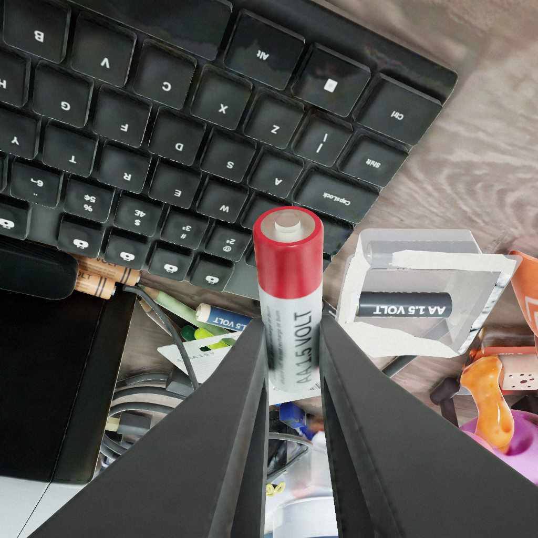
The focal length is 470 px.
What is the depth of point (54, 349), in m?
0.208
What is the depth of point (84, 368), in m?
0.210
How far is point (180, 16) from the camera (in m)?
0.135
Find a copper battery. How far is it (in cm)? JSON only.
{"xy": [107, 285], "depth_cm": 22.8}
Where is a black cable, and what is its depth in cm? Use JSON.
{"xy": [180, 381], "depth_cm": 30.3}
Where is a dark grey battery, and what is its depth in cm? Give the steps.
Position in the image: (433, 301)
Edge pixels: (403, 291), (403, 317)
Span in the image = 317 - 291 = 26 px
Actual span ≈ 1.4 cm
Distance from the camera = focal length · actual span / span in the image = 470 · 1.4 / 26 = 25.3 cm
